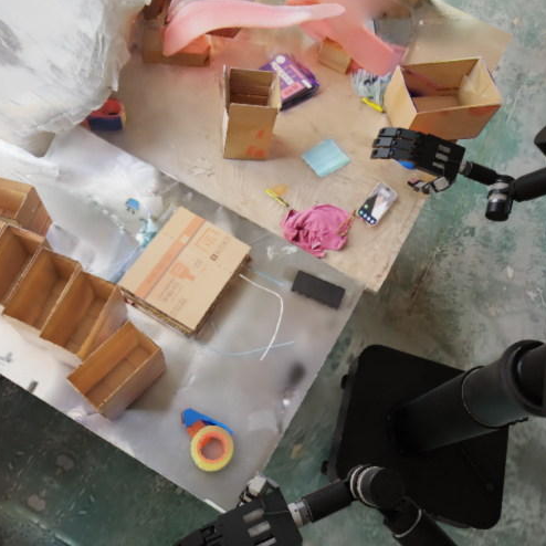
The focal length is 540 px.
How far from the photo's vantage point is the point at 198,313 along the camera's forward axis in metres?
1.538

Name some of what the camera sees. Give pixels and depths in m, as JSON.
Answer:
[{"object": "phone", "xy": [385, 196], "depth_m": 1.923}, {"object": "pink cloth", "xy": [313, 230], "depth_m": 1.814}, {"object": "pink foam sheet", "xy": [367, 41], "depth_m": 2.125}, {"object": "tall open carton", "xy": [260, 108], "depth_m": 1.666}, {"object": "open brown box", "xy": [86, 382], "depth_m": 1.449}]

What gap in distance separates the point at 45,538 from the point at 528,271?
245.4 centimetres

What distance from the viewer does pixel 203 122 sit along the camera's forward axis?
1.974 m

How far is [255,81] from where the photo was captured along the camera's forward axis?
175.8 centimetres

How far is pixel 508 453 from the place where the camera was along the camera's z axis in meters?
2.364

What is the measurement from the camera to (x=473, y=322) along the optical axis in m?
2.586

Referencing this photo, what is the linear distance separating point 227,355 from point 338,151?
0.866m

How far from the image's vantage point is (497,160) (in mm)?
3001

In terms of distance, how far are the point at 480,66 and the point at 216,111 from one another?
98.9cm

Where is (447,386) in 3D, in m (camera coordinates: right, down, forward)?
(0.495, 0.322, 1.547)

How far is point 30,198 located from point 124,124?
53.7 centimetres

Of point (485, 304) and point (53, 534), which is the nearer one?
point (53, 534)

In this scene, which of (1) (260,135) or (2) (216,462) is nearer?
(2) (216,462)

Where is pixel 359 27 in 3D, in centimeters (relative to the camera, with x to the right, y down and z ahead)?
(34.0, -96.3, 212.9)

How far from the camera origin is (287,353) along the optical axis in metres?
1.623

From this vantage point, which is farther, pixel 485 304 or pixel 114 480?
pixel 485 304

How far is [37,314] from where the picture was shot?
1562 millimetres
